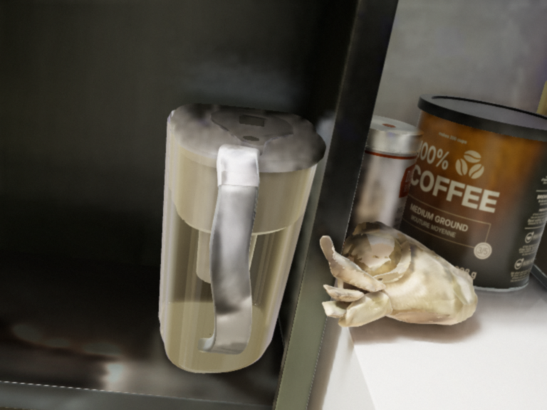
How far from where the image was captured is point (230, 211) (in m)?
0.609

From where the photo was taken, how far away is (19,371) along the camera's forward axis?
2.264 ft

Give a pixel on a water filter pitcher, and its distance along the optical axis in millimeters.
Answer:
(232, 234), 609 millimeters

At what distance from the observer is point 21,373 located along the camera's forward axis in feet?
2.255

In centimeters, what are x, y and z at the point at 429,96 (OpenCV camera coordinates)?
(16.8, -11.8, 82.6)

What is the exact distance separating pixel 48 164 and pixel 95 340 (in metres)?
0.253

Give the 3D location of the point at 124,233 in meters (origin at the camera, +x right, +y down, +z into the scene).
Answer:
(-0.184, 0.035, 0.945)

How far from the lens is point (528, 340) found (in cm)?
68.2

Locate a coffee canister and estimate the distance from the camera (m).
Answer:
(429, 102), 0.777 m

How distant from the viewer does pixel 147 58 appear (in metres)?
0.880

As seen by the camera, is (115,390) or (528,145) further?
(528,145)

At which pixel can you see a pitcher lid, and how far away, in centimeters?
(285, 149), 67.3 centimeters

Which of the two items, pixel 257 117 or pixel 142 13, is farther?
pixel 142 13

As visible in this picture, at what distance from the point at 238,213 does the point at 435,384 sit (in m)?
0.200

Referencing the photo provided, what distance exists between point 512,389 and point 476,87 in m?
0.445

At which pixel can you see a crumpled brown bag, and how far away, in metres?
(398,285), 0.626 metres

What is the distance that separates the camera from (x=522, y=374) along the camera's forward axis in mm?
615

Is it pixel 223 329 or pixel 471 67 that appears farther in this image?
pixel 471 67

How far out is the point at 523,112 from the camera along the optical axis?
2.818ft

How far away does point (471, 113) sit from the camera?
76.9 centimetres

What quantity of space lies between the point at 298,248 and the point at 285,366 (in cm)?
19.3
